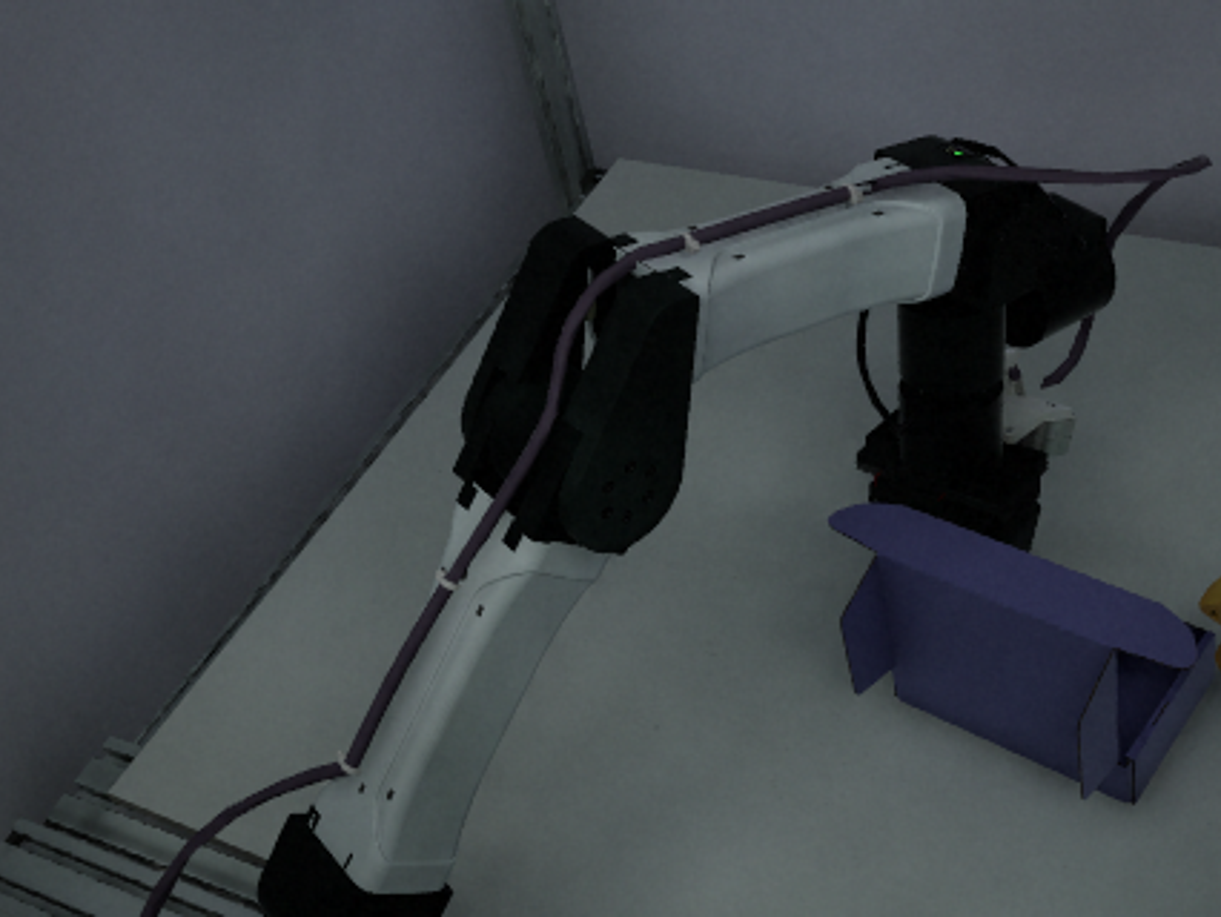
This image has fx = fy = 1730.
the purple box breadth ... 19.9 centimeters
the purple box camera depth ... 92.1 centimeters
